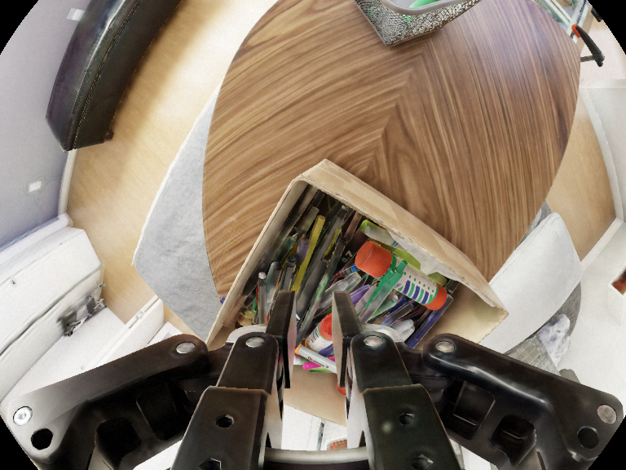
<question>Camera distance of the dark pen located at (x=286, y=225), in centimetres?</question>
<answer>Around 21.8 centimetres.</answer>
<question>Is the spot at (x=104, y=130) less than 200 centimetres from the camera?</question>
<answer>Yep</answer>
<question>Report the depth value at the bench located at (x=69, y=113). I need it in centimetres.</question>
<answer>I'd estimate 78.5 centimetres.</answer>
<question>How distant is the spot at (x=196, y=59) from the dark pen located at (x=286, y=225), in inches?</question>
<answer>roughly 54.7 inches</answer>
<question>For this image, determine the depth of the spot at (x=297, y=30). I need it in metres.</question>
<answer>Depth: 0.192 metres.</answer>
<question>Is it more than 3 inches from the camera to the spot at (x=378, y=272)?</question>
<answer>Yep</answer>
